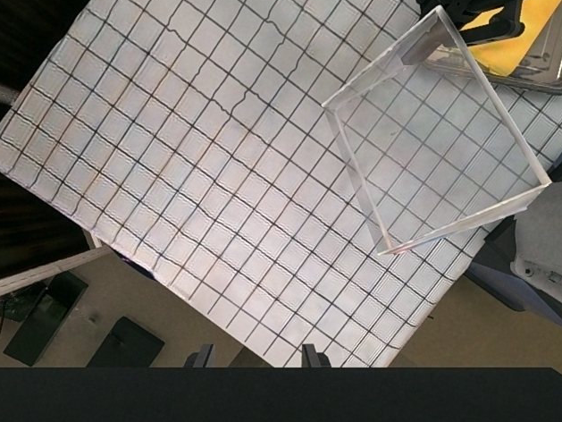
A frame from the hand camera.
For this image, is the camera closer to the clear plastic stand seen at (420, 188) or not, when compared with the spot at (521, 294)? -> yep
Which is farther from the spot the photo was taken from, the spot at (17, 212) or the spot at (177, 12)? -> spot at (17, 212)
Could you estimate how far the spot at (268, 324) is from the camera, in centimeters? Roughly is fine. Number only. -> 54
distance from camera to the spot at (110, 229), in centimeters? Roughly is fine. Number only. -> 52
